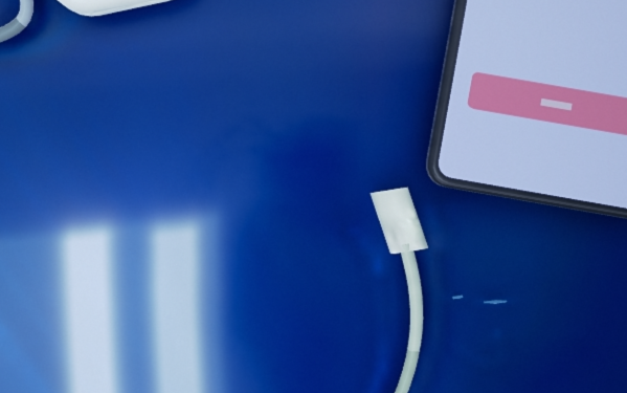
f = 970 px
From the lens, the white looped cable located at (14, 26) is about 334 mm away.
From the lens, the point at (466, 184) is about 336 mm away.
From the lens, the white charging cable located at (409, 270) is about 335 mm away.
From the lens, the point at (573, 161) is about 336 mm away.
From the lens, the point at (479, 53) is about 335 mm away.
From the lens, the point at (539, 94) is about 336 mm away.
